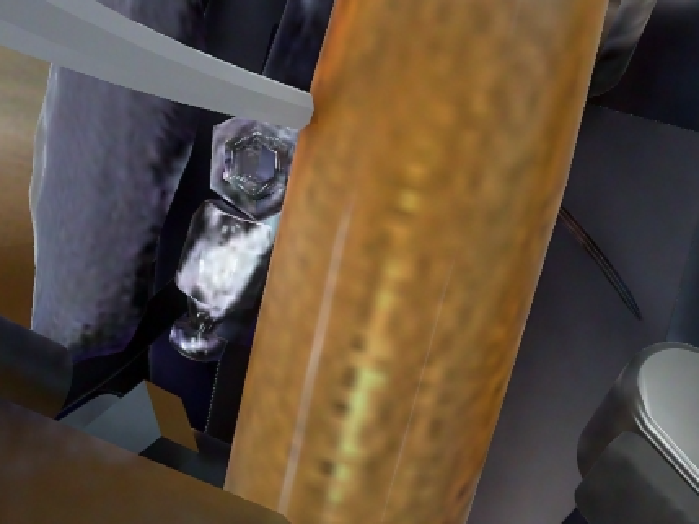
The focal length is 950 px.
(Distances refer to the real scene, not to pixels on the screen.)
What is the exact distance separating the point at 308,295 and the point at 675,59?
0.328 ft

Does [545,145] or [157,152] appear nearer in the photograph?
[545,145]

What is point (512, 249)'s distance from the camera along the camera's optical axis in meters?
0.08

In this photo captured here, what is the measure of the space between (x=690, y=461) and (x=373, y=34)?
56mm

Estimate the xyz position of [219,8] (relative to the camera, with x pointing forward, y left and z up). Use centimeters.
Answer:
(16.7, 2.3, 4.4)

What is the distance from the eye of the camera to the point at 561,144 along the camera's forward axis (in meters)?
0.08

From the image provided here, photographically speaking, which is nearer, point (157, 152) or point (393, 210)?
point (393, 210)

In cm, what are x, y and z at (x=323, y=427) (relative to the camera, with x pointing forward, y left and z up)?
(8.3, 0.2, -1.4)

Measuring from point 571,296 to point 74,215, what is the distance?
0.08m

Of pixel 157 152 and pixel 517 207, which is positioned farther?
pixel 157 152

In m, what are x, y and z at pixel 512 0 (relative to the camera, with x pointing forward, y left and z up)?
(0.070, -0.012, 0.020)

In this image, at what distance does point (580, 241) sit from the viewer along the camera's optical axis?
16.0cm

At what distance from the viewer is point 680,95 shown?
15.5 centimetres

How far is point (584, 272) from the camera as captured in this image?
0.16m

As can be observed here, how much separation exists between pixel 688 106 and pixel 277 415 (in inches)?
4.02

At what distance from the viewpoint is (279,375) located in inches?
3.34

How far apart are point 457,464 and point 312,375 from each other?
0.053ft

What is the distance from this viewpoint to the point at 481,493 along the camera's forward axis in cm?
17.2

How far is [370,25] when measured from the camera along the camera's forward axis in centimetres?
7.4

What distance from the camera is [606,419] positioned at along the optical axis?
10.7 centimetres
